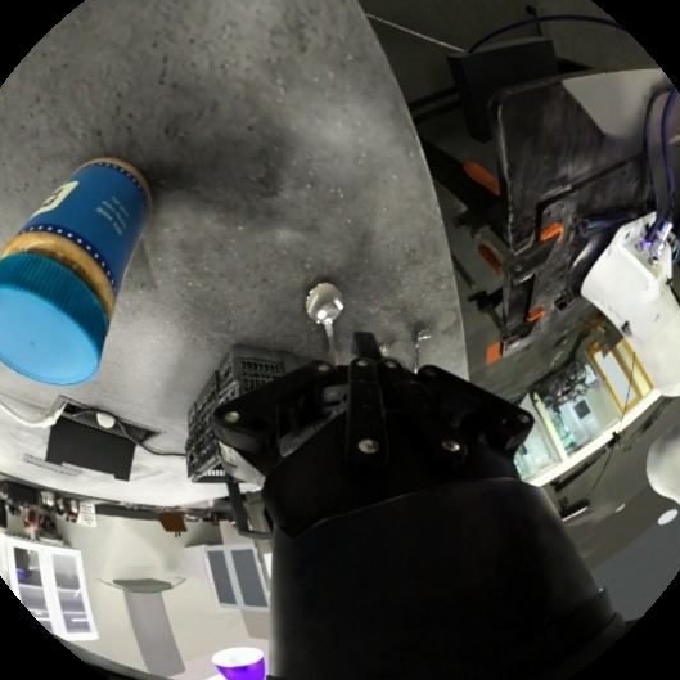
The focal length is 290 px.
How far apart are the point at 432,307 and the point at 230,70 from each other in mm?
341

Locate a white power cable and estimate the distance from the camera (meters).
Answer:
[52, 420], 0.303 meters

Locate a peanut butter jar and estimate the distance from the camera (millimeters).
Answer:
(70, 230), 79 millimeters

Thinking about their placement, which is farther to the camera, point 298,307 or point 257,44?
point 298,307

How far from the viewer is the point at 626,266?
0.819 feet

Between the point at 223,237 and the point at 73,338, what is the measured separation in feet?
0.492

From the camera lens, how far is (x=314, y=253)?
0.247 metres

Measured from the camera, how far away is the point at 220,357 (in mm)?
330

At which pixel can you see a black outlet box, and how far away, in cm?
(70, 447), 34.8 cm

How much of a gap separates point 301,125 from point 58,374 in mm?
205

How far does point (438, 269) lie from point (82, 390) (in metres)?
0.514

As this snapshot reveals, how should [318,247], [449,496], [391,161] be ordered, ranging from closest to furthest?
[449,496] < [391,161] < [318,247]

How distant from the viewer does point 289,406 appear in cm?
10.6

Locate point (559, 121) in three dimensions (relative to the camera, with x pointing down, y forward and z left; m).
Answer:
(-0.212, 0.163, -0.218)

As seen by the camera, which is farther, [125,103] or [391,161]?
[391,161]

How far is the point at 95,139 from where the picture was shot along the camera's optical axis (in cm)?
10.5

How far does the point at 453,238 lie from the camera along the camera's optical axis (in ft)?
5.146

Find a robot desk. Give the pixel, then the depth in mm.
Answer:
(553,144), 186 mm

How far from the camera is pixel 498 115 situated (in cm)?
16.2

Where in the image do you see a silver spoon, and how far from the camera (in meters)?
(327,304), 0.303 meters

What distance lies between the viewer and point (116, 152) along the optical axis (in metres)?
0.120

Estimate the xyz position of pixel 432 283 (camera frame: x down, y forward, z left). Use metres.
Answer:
(-0.067, 0.325, -0.110)
